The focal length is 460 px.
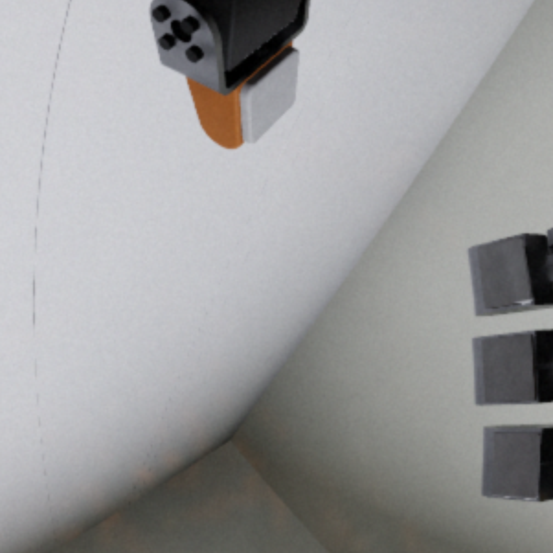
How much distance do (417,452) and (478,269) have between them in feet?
3.52

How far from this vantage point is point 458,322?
94.2cm

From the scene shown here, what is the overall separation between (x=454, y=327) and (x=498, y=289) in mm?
850

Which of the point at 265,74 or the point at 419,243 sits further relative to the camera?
the point at 419,243

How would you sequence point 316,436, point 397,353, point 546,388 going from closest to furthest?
point 546,388, point 397,353, point 316,436

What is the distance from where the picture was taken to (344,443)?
1.27 meters

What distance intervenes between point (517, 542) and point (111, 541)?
1.22m

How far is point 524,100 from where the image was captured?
28.63 inches

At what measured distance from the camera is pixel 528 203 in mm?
777

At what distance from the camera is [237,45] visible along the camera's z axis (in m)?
0.09

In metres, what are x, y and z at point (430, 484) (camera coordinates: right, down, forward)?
(0.417, 0.554, 1.092)

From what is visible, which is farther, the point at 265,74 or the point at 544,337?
the point at 544,337

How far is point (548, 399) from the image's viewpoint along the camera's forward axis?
0.493ft

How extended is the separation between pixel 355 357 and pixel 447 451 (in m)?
0.34

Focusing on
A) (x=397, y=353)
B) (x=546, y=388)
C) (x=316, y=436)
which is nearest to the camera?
(x=546, y=388)

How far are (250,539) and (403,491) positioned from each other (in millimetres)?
606

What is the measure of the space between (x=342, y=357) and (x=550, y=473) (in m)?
1.07

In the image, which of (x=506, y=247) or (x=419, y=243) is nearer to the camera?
(x=506, y=247)

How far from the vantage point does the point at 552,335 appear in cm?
15.6

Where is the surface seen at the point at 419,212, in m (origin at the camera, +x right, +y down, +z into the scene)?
(0.306, -0.141, 0.942)

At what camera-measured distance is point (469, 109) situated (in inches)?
31.75

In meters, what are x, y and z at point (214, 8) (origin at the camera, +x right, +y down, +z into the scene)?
(-0.013, -0.055, 0.082)

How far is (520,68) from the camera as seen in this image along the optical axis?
0.71 metres
